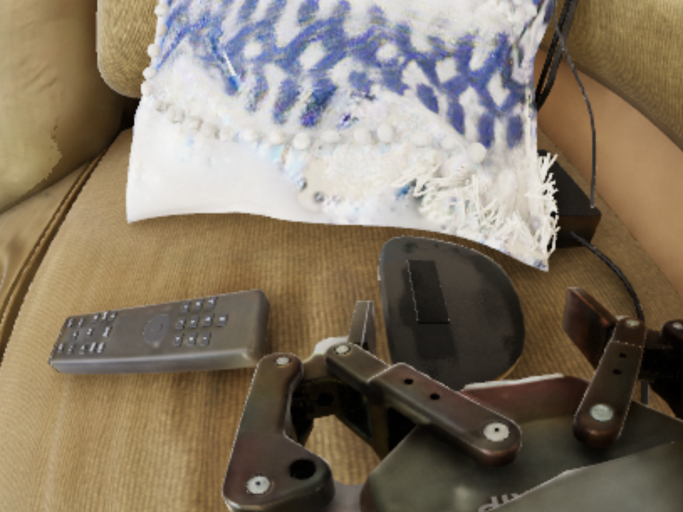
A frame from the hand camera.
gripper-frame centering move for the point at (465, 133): right by 10 millimetres; up by 79 millimetres
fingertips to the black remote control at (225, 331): 126 millimetres
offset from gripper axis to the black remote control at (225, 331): left by 124 millimetres; down by 20 millimetres
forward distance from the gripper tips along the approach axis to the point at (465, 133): 75 millimetres
